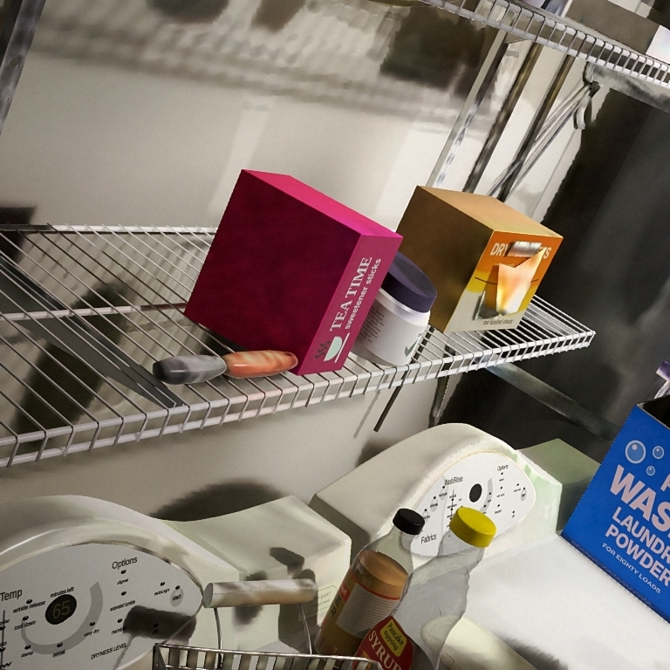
<question>Is the basket at pixel 268,596 nearer to the camera than the spot at 223,440, or the other way round?</question>
<answer>the basket at pixel 268,596</answer>
<question>The orange utensil at pixel 240,359 is how far from the camera?</question>
<answer>about 1.00 m</answer>
<question>which of the magenta box at pixel 264,270 and the spot at 632,498 does the camera see from farther away</question>
<answer>the spot at 632,498</answer>
<question>How far off is the spot at 621,387 from whoever took this picture?</question>
<answer>about 2.00 m</answer>
<question>What's the range from the camera to the spot at 78,440?</question>
<answer>about 1.42 m</answer>
<question>Which is nearest the camera out of the spot at 400,58 and the spot at 608,327?</question>
<answer>the spot at 400,58</answer>
<question>From the camera's point of view, is the spot at 640,102 more than 1 m away?</question>
<answer>yep</answer>
<question>What's the distance between the basket at pixel 268,596 and the magenta box at pixel 264,270?</question>
<answer>about 0.30 m</answer>
